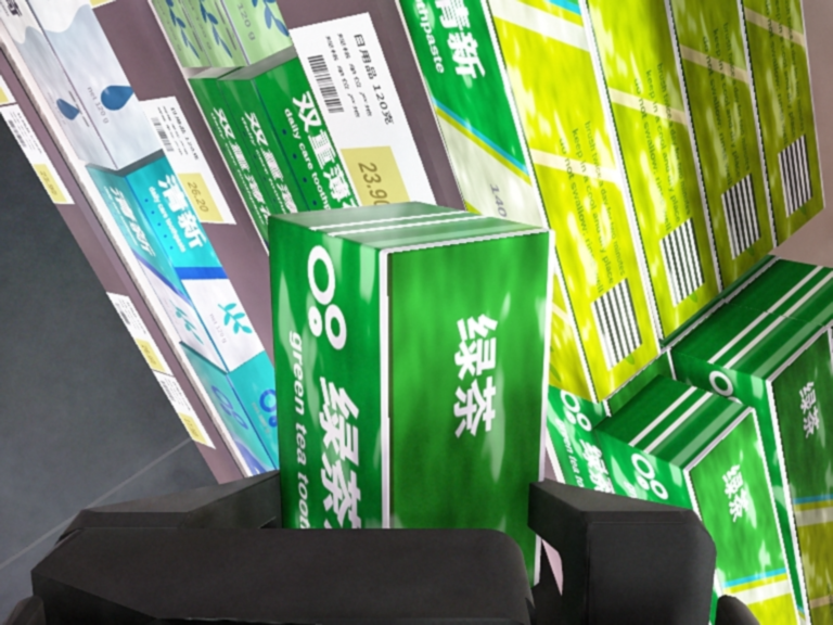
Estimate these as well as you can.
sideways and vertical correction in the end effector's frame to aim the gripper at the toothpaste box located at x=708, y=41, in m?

0.113 meters right, then 0.112 meters up

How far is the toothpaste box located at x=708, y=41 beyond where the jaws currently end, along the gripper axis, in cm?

approx. 13.8 centimeters

